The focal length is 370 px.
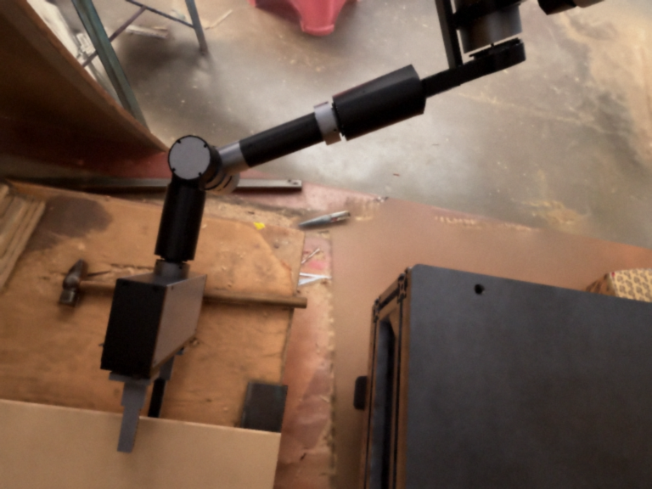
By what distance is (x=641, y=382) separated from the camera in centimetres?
30.2

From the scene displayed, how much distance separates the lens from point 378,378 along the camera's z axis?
37.1 centimetres

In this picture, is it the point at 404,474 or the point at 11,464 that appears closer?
the point at 404,474

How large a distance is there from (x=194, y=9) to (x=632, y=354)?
1.111 meters

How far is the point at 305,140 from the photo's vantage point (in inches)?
16.69

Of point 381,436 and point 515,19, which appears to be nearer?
point 381,436

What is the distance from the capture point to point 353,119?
40.7cm

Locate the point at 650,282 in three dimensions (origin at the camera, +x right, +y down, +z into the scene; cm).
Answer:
(61.7, 7.2, 70.3)

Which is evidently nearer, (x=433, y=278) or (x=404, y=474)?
(x=404, y=474)

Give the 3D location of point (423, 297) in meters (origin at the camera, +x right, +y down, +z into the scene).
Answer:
(0.080, 0.044, 0.306)

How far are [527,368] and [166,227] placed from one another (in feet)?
1.183

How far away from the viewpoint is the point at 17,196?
1.689 feet

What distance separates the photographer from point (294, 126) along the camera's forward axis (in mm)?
420

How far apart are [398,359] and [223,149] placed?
0.299 m

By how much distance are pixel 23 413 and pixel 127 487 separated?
5.47 inches

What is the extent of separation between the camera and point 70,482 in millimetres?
392

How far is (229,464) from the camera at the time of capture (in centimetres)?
41.2
